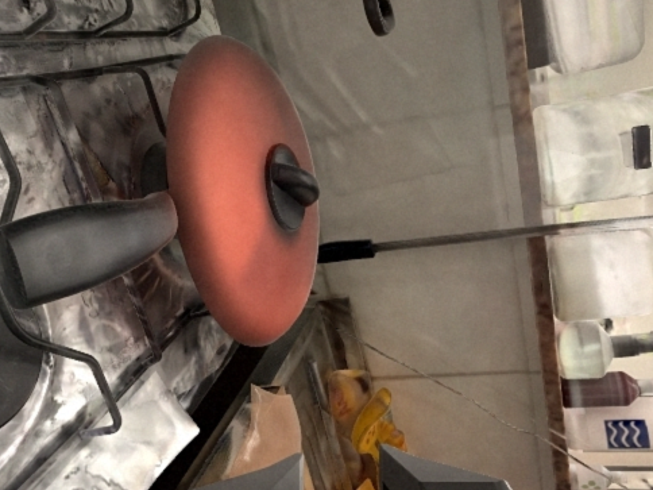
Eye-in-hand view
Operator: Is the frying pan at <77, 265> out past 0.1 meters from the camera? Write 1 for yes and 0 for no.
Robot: 1
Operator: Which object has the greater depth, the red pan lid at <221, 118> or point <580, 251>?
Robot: Point <580, 251>.
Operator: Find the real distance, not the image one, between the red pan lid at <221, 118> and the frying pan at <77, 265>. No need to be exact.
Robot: 0.18 meters.
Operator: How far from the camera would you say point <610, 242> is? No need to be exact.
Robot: 0.52 meters.
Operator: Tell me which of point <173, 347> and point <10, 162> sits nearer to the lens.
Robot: Point <10, 162>.
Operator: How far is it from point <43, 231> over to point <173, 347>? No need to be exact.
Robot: 0.25 meters.
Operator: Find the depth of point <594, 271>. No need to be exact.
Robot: 0.51 meters.
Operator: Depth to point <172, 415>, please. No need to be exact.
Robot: 0.38 meters.
